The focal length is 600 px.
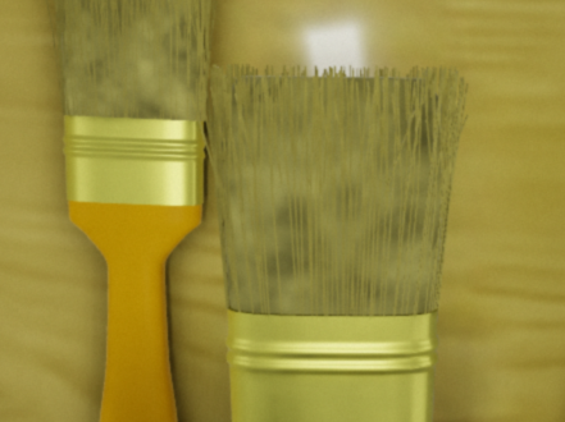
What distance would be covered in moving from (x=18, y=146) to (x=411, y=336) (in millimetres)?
132

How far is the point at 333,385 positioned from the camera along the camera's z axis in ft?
0.338

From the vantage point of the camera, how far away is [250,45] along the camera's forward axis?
17.1cm

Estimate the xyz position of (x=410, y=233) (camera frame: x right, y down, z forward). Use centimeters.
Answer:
(2.0, 0.4, 9.4)

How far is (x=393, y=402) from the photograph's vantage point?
0.337 feet

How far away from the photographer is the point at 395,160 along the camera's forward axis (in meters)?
0.088

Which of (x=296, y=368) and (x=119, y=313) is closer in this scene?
(x=296, y=368)

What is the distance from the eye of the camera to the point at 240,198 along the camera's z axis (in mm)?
96

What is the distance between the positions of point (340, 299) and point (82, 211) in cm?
9.7

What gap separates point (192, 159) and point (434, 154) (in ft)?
0.299

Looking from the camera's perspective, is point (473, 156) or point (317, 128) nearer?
point (317, 128)

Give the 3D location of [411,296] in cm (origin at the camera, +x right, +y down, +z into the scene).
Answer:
(2.2, 1.4, 9.8)

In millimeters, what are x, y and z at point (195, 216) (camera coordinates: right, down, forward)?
(-24, 2, 170)

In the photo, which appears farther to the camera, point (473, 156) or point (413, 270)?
point (473, 156)

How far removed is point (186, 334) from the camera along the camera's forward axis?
18.5 centimetres

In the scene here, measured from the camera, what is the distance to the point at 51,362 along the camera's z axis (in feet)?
0.624

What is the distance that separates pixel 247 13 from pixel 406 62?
4.7 cm

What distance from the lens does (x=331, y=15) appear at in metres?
0.168

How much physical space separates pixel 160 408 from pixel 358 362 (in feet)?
0.314

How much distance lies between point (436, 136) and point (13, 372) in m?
0.159

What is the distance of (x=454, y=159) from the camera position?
0.303 feet
